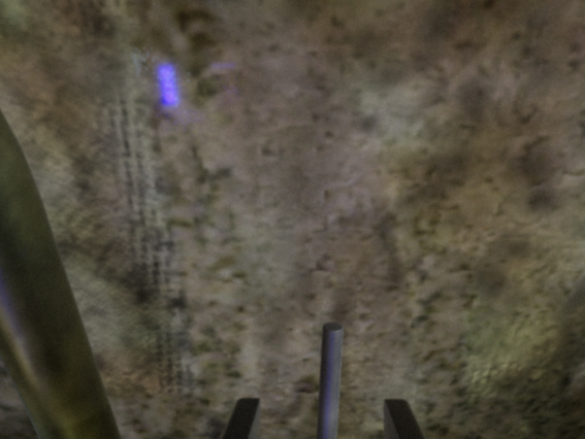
Question: pixel x=80, y=318 less than 0.05 meters from the end effector fingertips
(A) Yes
(B) No
Answer: (B)

Question: Aligning with pixel x=502, y=191. Lateral correction? Vertical correction?
(A) right: 0.074 meters, then down: 0.075 meters
(B) left: 0.074 meters, then up: 0.075 meters
(C) right: 0.074 meters, then up: 0.075 meters
(D) left: 0.074 meters, then down: 0.075 meters
Answer: (C)

Question: Please report the left/right offset of pixel x=269, y=368 from the gripper.
(A) right: 0.024 meters
(B) left: 0.024 meters
Answer: (B)

Question: how far ahead along the gripper direction is pixel x=502, y=191
(A) 0.035 meters
(B) 0.050 meters
Answer: (B)

Question: Project the fingertip-to-pixel x=269, y=368 vector onto the approach axis: how long is it?
(A) 0.099 meters
(B) 0.049 meters
(C) 0.024 meters
(D) 0.201 meters
Answer: (A)

